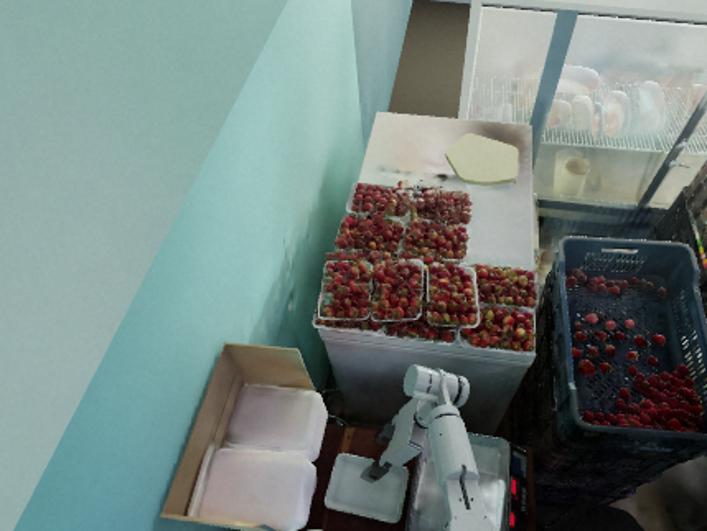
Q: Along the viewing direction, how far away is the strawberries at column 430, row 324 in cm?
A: 135 centimetres
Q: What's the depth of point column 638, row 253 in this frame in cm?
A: 141 centimetres
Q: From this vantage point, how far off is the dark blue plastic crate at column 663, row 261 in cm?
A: 142 centimetres
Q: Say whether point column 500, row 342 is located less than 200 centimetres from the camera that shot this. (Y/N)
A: Y
